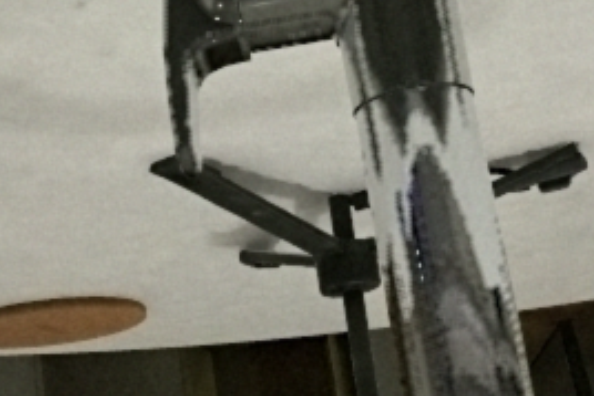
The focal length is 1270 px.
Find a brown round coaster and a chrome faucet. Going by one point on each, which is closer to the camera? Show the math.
Brown round coaster: pixel (109, 319), depth ≈ 119.3 cm
Chrome faucet: pixel (420, 175), depth ≈ 37.3 cm
Depths: 37.3 < 119.3
Answer: chrome faucet
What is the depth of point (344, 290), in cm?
89.2
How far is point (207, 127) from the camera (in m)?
0.735
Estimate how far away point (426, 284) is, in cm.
36.6
